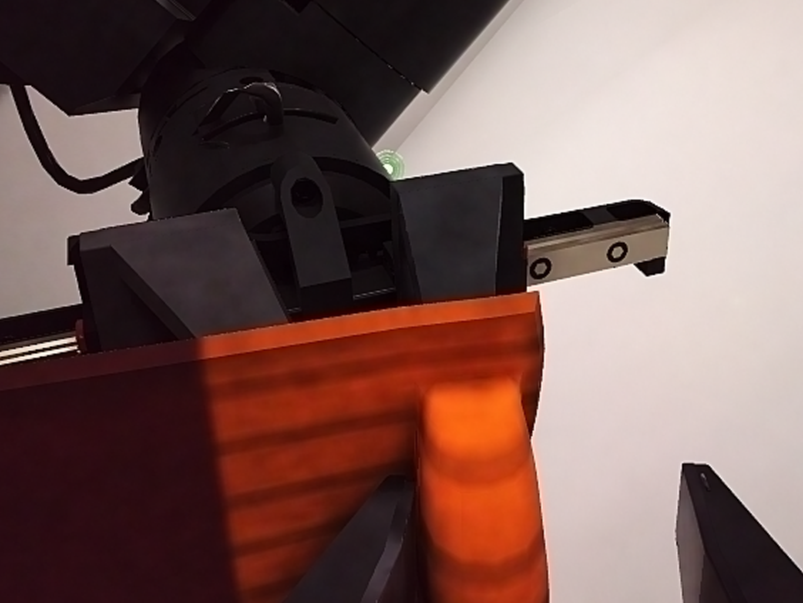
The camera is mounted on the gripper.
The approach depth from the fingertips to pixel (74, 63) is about 0.146 m.
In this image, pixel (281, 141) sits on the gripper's left.
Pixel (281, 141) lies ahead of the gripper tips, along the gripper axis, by 0.107 m.
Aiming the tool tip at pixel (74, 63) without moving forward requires 0.117 m to the left and 0.006 m up.
